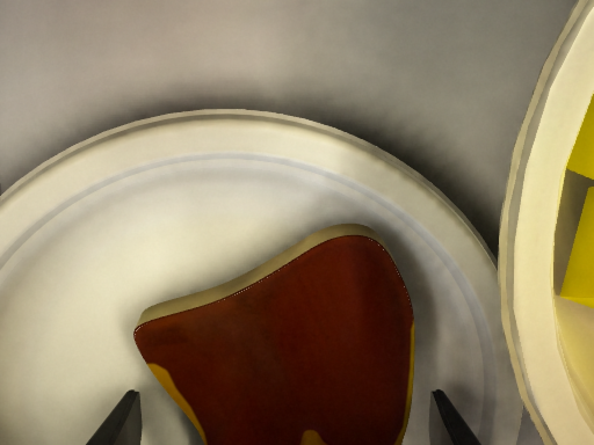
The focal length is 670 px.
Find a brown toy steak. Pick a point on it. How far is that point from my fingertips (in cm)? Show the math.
Where the fingertips would meet: at (285, 409), depth ≈ 17.1 cm
Brown toy steak: at (250, 365), depth ≈ 16.0 cm
Forward = object depth - fingertip depth = 16.0 - 17.1 = -1.1 cm
Right of the fingertips ≈ -0.8 cm
Down from the fingertips ≈ -1.4 cm
Distance = √(forward² + right² + down²) = √((-1.1)² + (-0.8)² + (-1.4)²) = 2.0 cm
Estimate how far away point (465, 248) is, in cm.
15.5
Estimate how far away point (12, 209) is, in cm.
14.2
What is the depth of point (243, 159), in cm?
14.8
